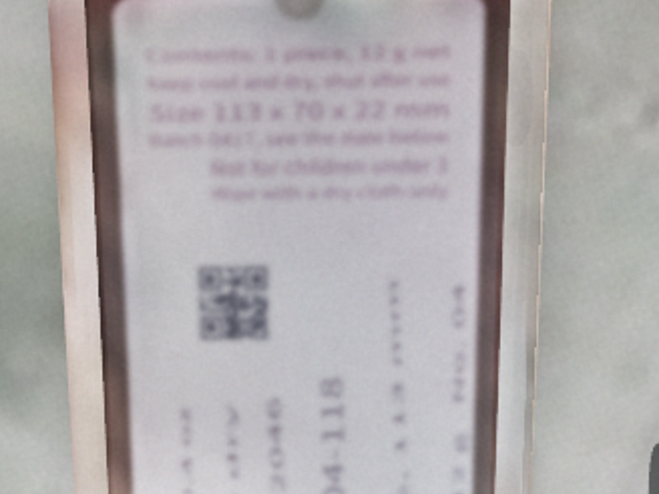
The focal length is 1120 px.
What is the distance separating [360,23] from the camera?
14.4 cm

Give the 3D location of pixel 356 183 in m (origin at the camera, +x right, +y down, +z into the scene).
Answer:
(0.003, -0.008, 0.148)

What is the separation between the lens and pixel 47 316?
0.174 metres

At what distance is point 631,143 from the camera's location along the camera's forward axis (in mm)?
167

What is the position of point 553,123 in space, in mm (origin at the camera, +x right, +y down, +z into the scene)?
(33, -18, 166)

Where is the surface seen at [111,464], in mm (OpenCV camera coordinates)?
(-30, 30, 156)

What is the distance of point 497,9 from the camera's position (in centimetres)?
14.3

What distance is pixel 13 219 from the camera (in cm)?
17.0

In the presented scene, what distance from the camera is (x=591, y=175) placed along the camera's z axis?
0.554ft

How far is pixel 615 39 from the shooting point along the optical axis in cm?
16.5

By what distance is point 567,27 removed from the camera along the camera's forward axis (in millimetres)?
165

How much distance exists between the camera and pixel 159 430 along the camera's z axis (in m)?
0.155
